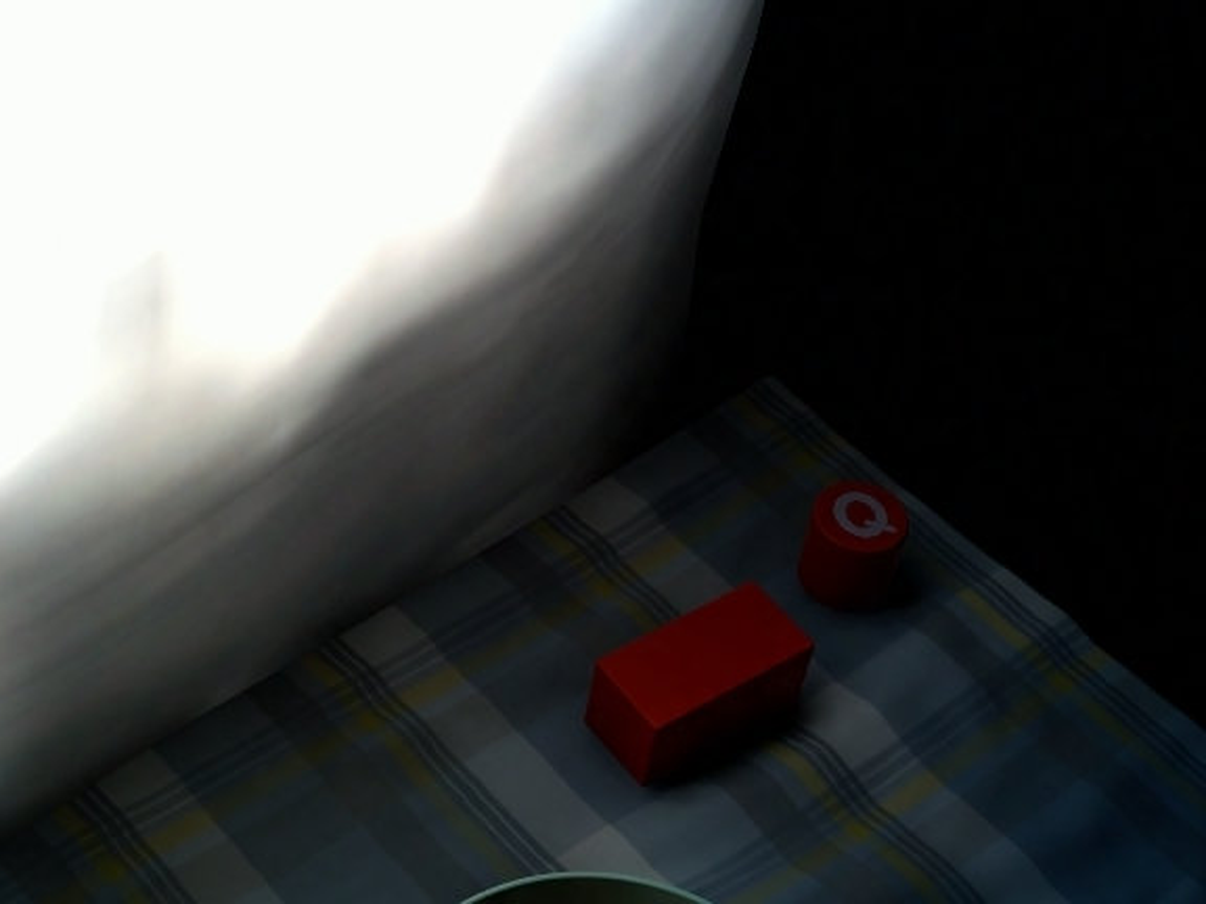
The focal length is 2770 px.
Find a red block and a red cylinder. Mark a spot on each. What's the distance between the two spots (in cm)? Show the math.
Red block: at (652, 699), depth ≈ 78.2 cm
Red cylinder: at (855, 545), depth ≈ 82.7 cm
Offset across the image ≈ 7.7 cm
Depth offset = 82.7 - 78.2 = 4.5 cm
Straight-line distance = √(offset across the image² + depth offset²) = √(7.7² + 4.5²) = 8.9 cm
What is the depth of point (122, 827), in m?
0.773
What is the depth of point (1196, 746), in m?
0.820
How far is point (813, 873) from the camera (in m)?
0.778
